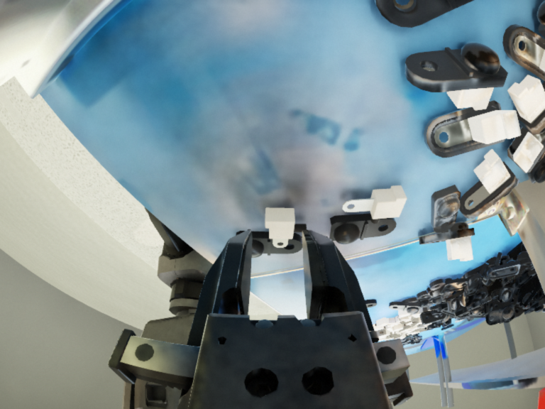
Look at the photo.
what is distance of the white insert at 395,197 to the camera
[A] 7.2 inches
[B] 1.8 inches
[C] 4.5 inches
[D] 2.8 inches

C

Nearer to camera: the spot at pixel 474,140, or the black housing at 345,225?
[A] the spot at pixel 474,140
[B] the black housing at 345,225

A

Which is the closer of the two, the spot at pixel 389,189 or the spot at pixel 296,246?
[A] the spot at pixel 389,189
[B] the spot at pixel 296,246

A

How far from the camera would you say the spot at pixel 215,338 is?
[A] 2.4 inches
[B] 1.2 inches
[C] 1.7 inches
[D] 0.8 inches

C

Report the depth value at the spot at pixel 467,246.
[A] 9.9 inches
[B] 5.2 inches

B

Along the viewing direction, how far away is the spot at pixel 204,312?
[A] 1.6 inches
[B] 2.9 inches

B

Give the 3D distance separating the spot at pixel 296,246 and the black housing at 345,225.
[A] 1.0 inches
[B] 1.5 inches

B

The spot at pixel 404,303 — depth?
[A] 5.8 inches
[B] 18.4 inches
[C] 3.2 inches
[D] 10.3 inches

D

